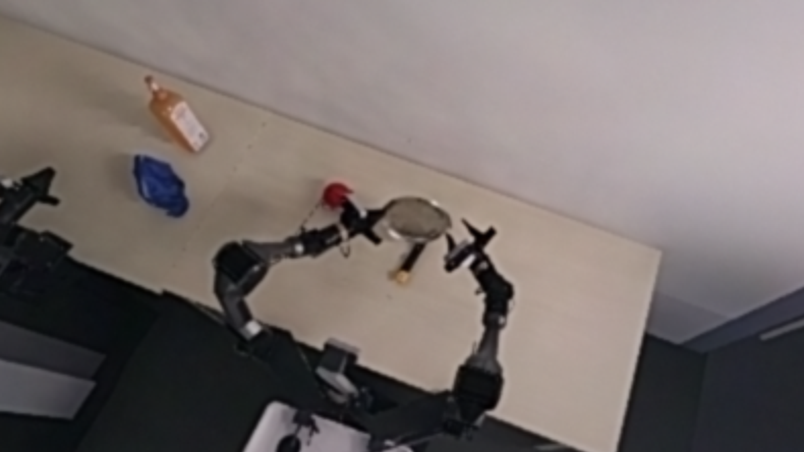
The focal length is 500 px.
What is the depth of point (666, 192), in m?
1.372
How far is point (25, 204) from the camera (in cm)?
130.5
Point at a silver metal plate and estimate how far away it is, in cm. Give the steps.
Position in the image: (426, 216)
Endpoints: (381, 219), (447, 219)
Span in the image = 447 − 381 = 66 px
Real span ≈ 19.7 cm
Distance from the camera = focal length × real span ÷ span in the image = 500 × 19.7 ÷ 66 = 149.2 cm
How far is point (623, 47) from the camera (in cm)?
101.4
